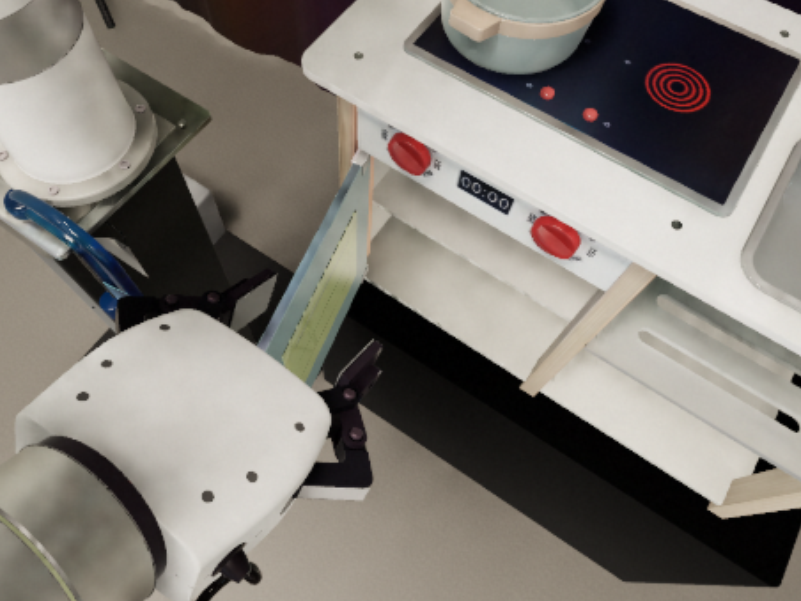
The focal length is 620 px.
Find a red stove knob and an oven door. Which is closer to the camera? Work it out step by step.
Red stove knob: pixel (417, 162), depth ≈ 50.3 cm
Oven door: pixel (344, 222), depth ≈ 57.2 cm
Comparison: 50.3 < 57.2
Closer to the camera: red stove knob
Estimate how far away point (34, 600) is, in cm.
18.7
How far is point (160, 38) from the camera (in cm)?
157.4
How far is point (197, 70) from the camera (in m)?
1.53
